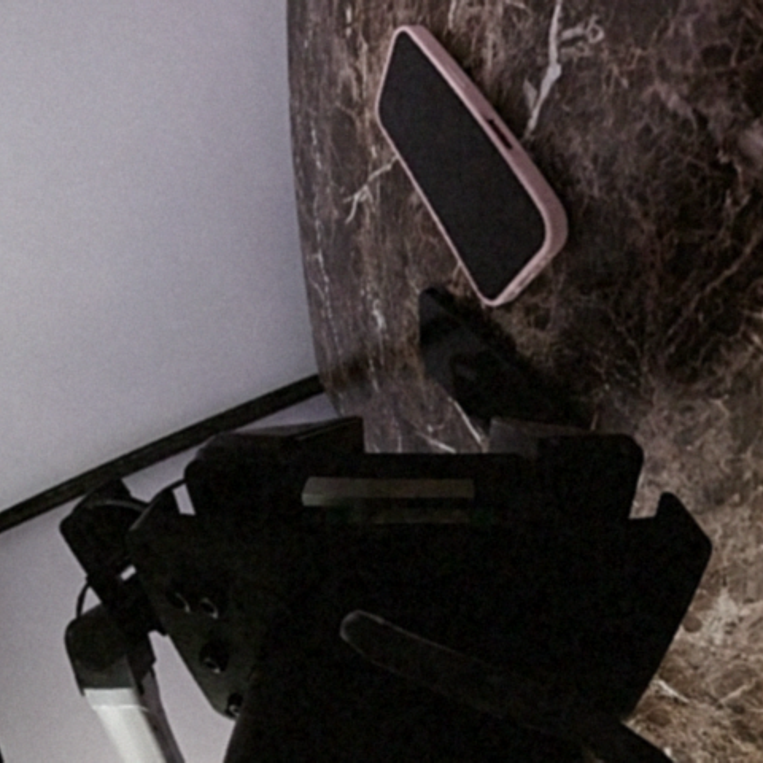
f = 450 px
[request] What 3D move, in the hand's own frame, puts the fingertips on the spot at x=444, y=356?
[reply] The TCP reaches the spot at x=444, y=356 after a tool-frame translation of 0.9 centimetres to the right, 1.1 centimetres down and 13.6 centimetres forward.
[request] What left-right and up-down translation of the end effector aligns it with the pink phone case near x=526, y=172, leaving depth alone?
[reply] Translate 4.0 centimetres to the right and 9.8 centimetres up.
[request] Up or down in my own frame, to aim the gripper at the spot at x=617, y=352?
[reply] In the gripper frame, the vertical direction toward the spot at x=617, y=352 is up.
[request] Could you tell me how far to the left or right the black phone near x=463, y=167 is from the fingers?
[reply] Roughly 1.6 centimetres to the right.
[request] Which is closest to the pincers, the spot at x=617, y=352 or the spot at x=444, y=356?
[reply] Pretty sure it's the spot at x=617, y=352.
